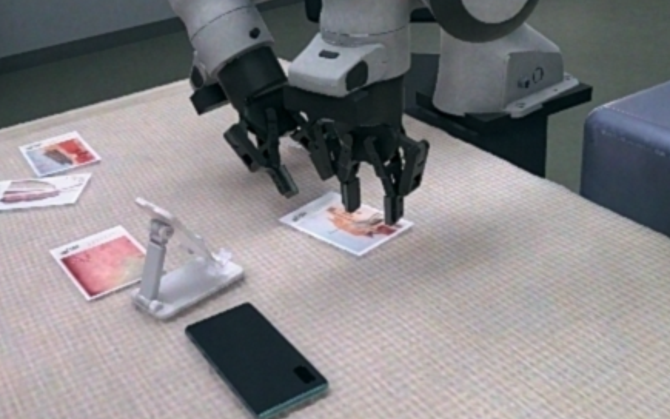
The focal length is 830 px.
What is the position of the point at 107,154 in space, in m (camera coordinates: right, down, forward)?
(-0.337, -0.080, 1.237)

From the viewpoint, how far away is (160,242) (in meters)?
0.830

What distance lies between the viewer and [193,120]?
1328 millimetres

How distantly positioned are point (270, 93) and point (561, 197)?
14.53 inches

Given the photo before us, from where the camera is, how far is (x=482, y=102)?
1.188m

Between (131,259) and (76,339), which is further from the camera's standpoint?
(131,259)

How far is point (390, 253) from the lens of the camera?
0.913m

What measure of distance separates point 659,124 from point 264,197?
522 millimetres

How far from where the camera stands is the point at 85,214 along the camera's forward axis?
1.067m

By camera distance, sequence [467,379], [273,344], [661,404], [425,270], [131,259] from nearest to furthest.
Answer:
[661,404], [467,379], [273,344], [425,270], [131,259]

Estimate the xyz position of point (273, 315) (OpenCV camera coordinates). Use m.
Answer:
(-0.062, 0.106, 0.829)

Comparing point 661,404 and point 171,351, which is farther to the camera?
point 171,351

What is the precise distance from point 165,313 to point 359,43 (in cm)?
32.7

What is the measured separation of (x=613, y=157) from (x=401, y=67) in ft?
1.468

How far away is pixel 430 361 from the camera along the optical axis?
0.740 meters

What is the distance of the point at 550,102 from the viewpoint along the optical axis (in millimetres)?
1212

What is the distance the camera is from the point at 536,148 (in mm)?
1255
